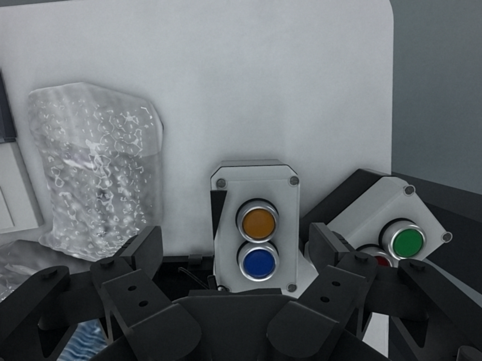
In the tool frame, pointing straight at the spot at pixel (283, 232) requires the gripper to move down.
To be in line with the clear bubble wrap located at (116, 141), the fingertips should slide 103 mm left.
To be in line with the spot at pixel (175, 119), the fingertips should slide 55 mm left.
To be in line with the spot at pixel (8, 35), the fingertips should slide 191 mm left.
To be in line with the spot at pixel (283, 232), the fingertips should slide 36 mm right.
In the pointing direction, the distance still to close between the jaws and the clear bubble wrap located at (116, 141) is 78 mm.
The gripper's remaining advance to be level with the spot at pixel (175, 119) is 98 mm.
